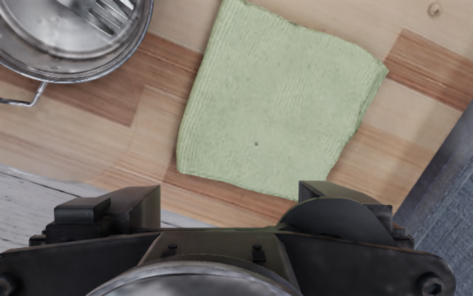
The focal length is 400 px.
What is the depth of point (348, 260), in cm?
8.5
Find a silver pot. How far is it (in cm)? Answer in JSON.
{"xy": [62, 41], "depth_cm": 22.4}
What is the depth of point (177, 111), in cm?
24.6
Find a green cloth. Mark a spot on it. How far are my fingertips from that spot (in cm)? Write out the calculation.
Where the fingertips would meet: pixel (229, 209), depth ~ 15.2 cm
Green cloth: pixel (273, 125), depth ~ 24.4 cm
Ahead = object depth - fingertip depth = 24.4 - 15.2 = 9.2 cm
Right of the fingertips ~ 2.5 cm
Down from the fingertips ~ -3.7 cm
Total distance = sqrt(ahead**2 + right**2 + down**2) = sqrt(9.2**2 + 2.5**2 + (-3.7)**2) = 10.2 cm
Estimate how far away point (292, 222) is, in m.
0.095
